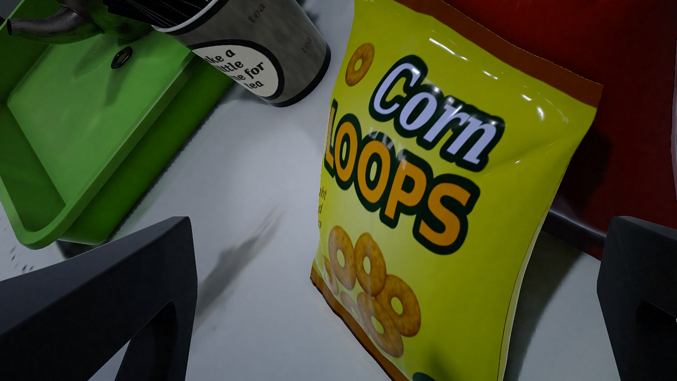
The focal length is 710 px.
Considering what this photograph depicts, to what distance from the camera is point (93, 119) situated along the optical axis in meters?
0.57

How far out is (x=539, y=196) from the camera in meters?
0.20

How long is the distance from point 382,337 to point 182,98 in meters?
0.26

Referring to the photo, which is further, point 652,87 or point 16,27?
point 16,27

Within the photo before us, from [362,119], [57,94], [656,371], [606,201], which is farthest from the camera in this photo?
[57,94]

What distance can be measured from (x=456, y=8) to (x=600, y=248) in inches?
4.02

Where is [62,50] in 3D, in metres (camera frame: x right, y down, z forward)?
(-0.268, -0.136, 0.692)

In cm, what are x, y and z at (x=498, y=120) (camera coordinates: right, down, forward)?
(4.7, -2.1, 20.9)

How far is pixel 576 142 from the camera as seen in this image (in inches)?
7.51

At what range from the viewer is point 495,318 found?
22.6 centimetres

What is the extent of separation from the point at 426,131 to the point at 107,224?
0.31 meters

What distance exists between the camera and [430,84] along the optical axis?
9.13 inches

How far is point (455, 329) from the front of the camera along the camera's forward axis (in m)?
0.23

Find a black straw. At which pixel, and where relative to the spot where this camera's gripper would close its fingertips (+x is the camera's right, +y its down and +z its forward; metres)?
[173,17], offset (-0.094, -0.098, 0.250)

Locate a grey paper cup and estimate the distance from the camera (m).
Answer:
(249, 33), 0.380 m

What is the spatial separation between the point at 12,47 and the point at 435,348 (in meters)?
0.62

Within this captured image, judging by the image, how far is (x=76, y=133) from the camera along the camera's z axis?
58.0 centimetres

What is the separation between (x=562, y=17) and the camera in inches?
8.23

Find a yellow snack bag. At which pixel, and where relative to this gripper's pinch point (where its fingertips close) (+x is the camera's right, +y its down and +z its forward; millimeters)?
(424, 112), offset (18, -35, 117)

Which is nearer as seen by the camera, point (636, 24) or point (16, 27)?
point (636, 24)
